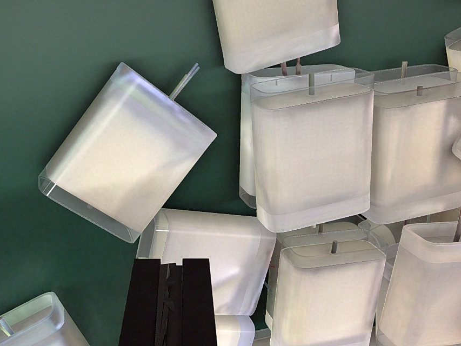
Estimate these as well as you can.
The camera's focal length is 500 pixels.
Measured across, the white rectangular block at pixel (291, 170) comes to 4.1cm.
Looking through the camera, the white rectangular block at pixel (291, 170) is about 17.0cm away.
